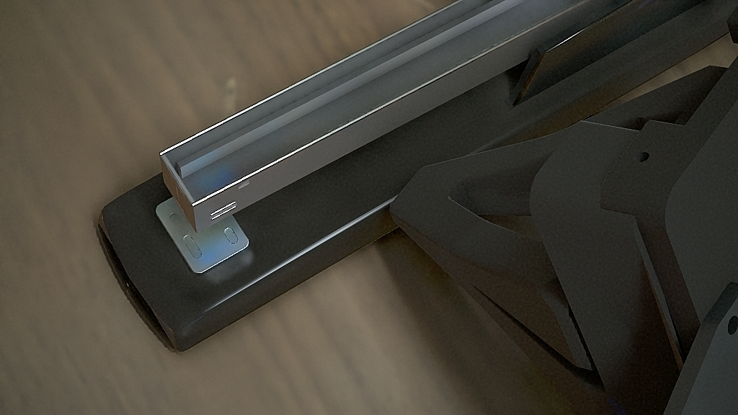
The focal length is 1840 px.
Could you work out the distance between the surface at column 579, row 405 and the surface at column 168, row 223? Answer: ~10 centimetres
Which of the surface at column 168, row 223 and the surface at column 579, row 338 is the camera farther from? Answer: The surface at column 168, row 223
Can you tell how far the surface at column 557, row 383 is from the camera? Answer: ~37 centimetres
the depth at the surface at column 698, row 106? Answer: ~36 centimetres
The surface at column 620, row 330 vs the surface at column 14, row 159: is the first one nearer the camera? Answer: Yes
